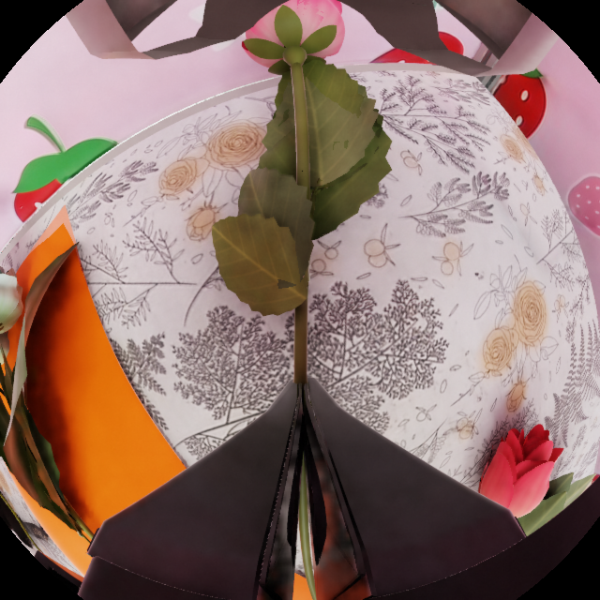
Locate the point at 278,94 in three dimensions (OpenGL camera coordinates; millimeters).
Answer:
(-10, 95, -91)

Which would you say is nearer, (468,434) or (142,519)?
(142,519)

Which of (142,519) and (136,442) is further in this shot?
(136,442)

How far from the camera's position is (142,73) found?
10.7 centimetres

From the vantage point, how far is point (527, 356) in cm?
11.8

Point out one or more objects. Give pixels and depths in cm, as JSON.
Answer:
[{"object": "white fake flower", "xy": [43, 281], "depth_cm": 9.8}, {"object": "pink fake flower", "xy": [312, 137], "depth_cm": 8.2}]

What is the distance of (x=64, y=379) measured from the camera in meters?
0.115

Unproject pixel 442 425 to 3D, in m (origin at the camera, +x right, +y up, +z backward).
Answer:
(0.080, -0.070, -0.115)

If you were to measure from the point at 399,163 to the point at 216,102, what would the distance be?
0.149m

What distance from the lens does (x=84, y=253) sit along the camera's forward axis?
12.7cm

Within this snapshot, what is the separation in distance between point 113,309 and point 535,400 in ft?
0.931

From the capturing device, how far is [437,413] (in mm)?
116

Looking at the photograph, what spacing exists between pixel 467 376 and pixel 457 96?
22.4 cm

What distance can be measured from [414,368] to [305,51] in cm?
15.7

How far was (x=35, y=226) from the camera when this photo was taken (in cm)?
13.0

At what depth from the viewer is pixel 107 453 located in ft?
0.361

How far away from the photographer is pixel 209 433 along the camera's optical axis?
0.116 metres
